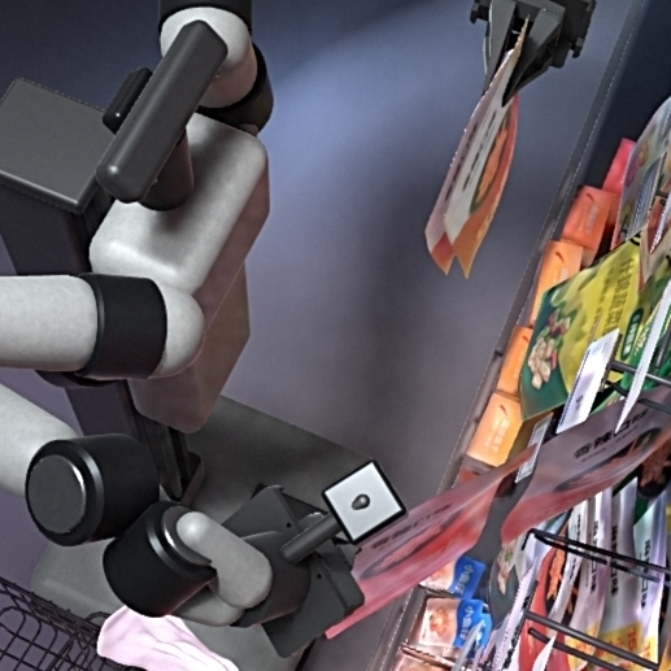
| measured depth of the sachet at (452, 617) | 201 cm. |
| distance camera to pixel (560, 396) | 191 cm. |
| shallower of pixel (574, 235) and pixel (43, 280) | Pixel (43, 280). |
